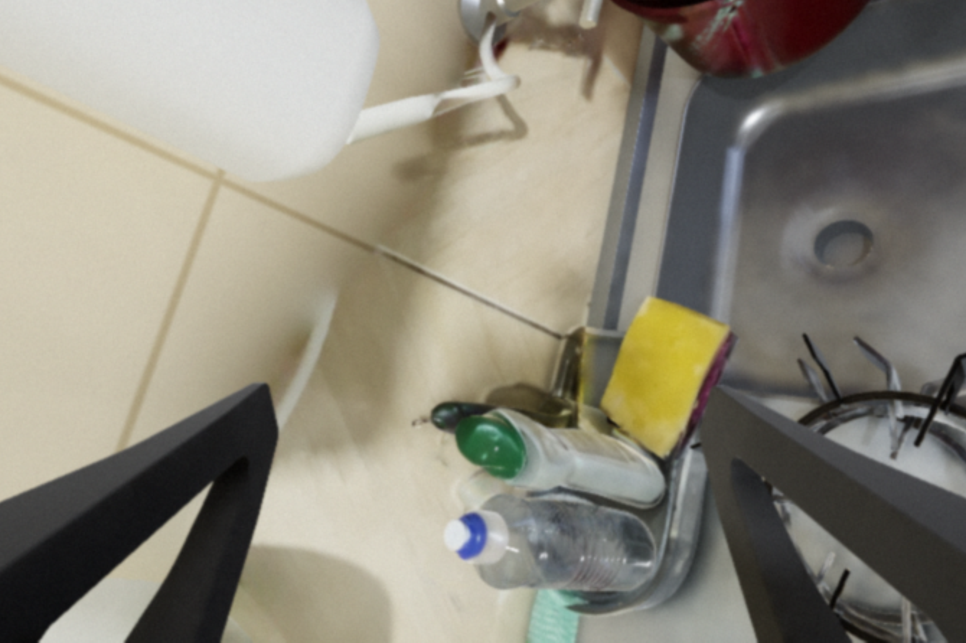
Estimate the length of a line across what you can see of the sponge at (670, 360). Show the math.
True span: about 12.2 cm
Opposite edges: (635, 439), (694, 310)
Apparent span = sqrt((694 - 635)^2 + (439 - 310)^2) = 142 px
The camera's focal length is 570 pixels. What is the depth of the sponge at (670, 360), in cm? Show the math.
Distance = focal length * true span / apparent span = 570 * 12.2 / 142 = 49.0 cm
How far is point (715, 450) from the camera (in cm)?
11.3
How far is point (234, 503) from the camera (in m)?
0.101
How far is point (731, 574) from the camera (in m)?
0.478
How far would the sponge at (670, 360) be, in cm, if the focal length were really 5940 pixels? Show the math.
Distance = focal length * true span / apparent span = 5940 * 12.2 / 142 = 510.3 cm
